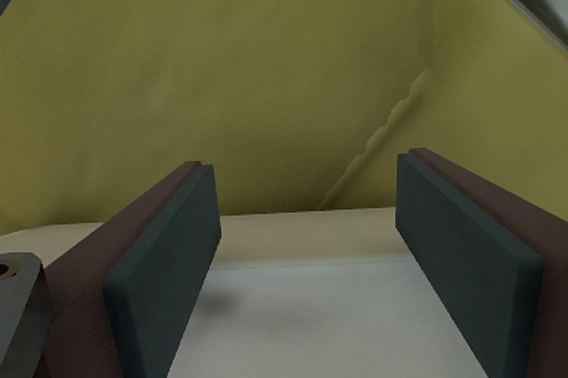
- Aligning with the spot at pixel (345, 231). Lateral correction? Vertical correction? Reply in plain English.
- Roughly 1 centimetre right and 2 centimetres down.
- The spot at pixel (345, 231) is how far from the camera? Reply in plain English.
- The depth is 13 centimetres.
